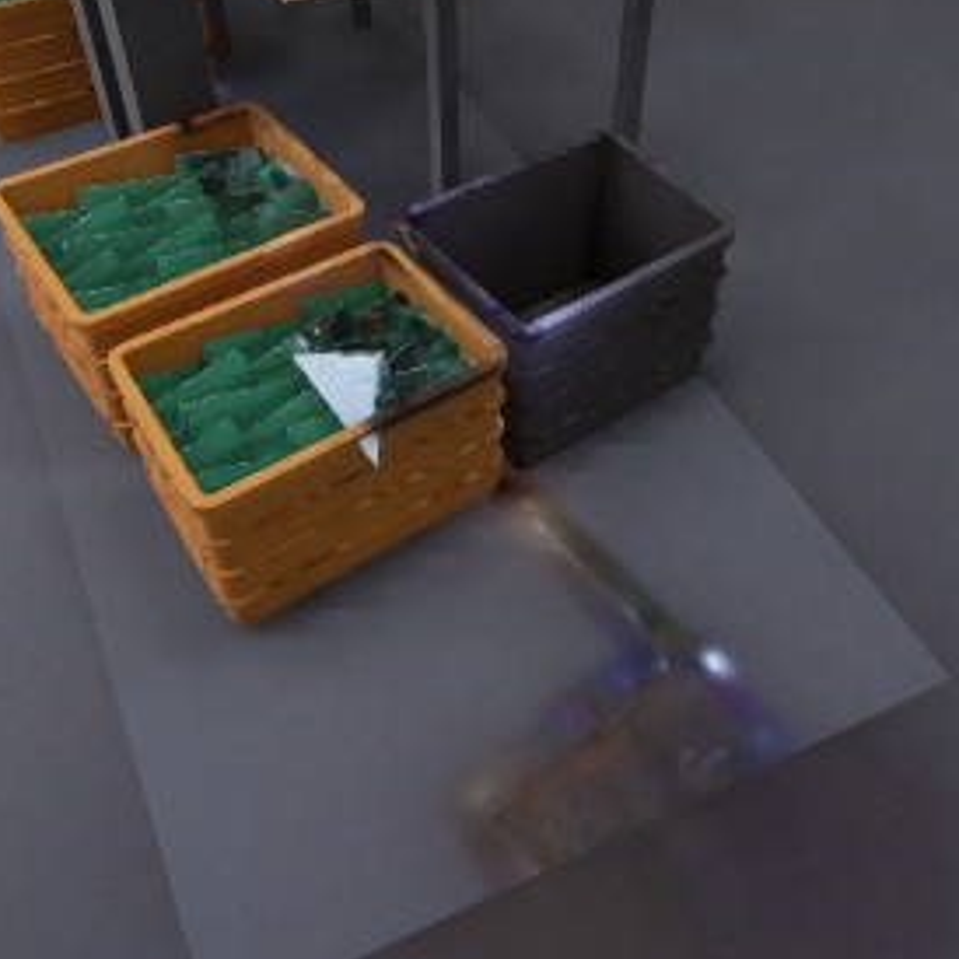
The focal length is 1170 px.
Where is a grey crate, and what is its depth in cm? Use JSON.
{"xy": [607, 274], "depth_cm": 225.4}
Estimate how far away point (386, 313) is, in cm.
185.9
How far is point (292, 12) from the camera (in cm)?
298.8
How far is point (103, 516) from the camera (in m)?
1.864
